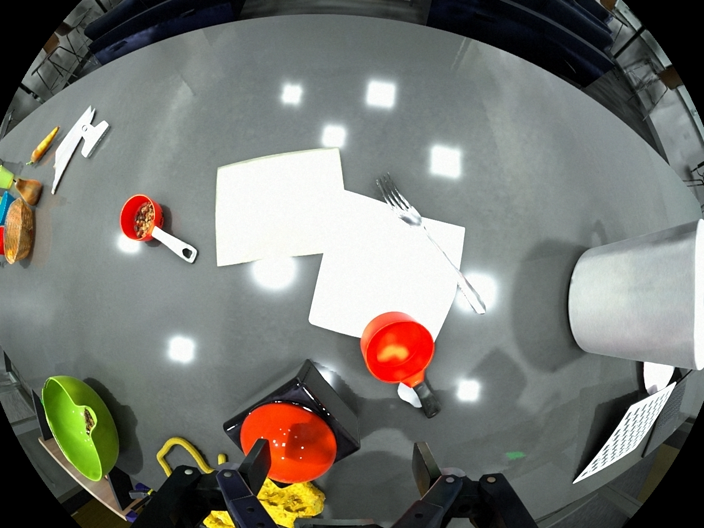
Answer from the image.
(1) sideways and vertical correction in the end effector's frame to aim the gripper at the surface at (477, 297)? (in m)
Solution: Right: 0.158 m / up: 0.090 m.
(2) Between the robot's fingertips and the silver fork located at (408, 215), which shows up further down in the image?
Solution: The robot's fingertips.
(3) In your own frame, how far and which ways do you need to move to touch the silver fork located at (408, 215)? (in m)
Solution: Right: 0.073 m / up: 0.188 m / forward: 0.142 m.
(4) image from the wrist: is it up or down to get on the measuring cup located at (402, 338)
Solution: Up.
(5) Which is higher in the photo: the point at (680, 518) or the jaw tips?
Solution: The jaw tips.
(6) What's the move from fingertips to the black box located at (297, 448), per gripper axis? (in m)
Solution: Left: 0.036 m / down: 0.026 m / forward: 0.032 m.
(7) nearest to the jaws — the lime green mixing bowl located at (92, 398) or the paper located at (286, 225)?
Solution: The paper.
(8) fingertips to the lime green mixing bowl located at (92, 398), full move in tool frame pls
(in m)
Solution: Left: 0.394 m / down: 0.083 m / forward: 0.089 m.
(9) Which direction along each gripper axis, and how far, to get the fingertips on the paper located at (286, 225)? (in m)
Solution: Left: 0.070 m / up: 0.176 m / forward: 0.142 m.
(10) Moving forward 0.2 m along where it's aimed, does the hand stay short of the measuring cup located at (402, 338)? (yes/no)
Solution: No.
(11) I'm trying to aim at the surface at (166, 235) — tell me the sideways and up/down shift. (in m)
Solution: Left: 0.229 m / up: 0.166 m.
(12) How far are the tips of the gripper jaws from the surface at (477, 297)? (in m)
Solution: Around 0.231 m.
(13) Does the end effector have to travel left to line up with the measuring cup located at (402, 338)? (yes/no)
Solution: No.
